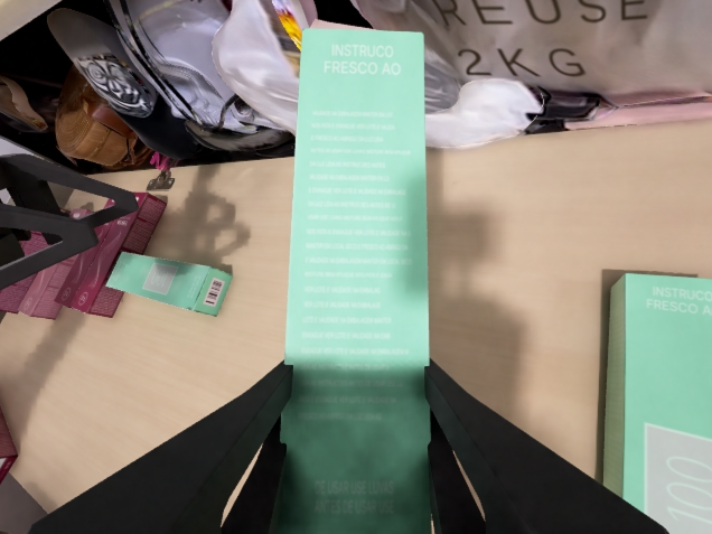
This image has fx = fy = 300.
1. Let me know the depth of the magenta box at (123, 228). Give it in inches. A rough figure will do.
17 in.
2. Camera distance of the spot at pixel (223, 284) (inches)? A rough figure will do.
13 in.
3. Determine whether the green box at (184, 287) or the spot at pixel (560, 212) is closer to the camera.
The spot at pixel (560, 212).
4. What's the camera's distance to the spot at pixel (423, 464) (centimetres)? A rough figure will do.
9 cm.
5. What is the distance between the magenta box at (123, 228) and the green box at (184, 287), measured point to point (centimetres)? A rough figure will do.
18 cm.
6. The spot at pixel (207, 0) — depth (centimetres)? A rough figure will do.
25 cm.
